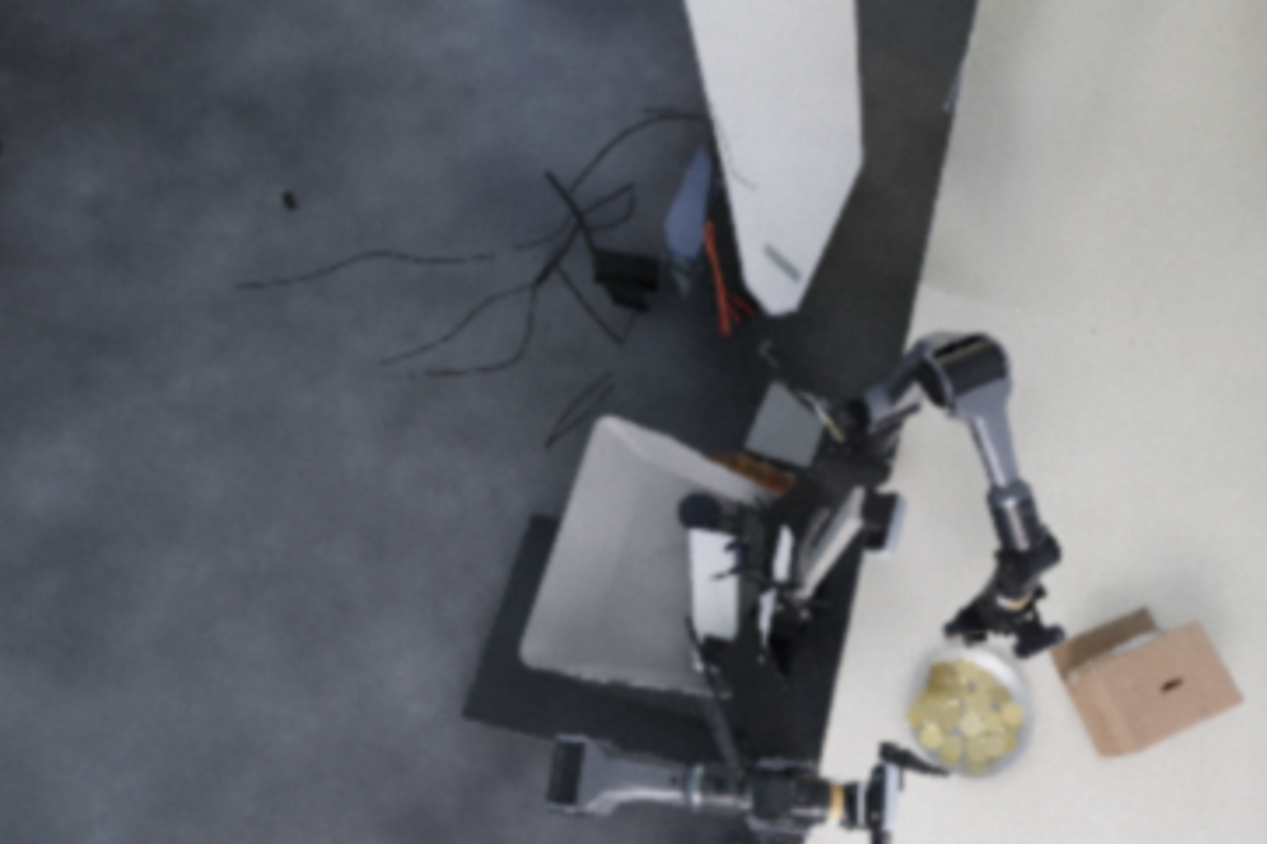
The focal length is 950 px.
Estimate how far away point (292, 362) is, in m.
2.368
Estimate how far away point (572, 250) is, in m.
2.543
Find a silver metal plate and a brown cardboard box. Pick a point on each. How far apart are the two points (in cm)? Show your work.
Silver metal plate: pixel (1002, 677), depth ≈ 149.0 cm
Brown cardboard box: pixel (1121, 716), depth ≈ 138.3 cm
Gap across the image ≈ 14.8 cm
Depth gap = 149.0 - 138.3 = 10.7 cm
Total distance = √(gap across the image² + depth gap²) = √(14.8² + 10.7²) = 18.3 cm
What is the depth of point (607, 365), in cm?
244.0
